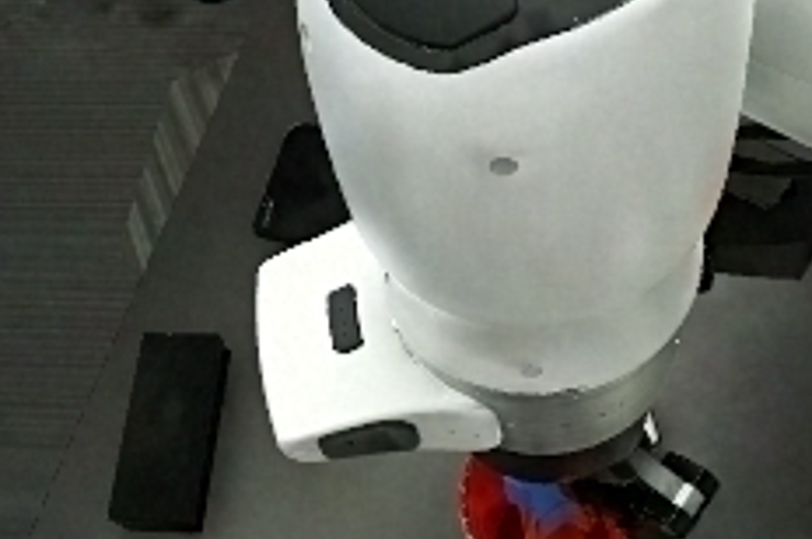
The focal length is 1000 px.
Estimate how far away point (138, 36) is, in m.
1.913
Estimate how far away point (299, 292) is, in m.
0.302
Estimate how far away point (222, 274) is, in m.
0.693
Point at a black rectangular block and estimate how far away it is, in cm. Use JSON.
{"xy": [194, 372], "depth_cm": 63.4}
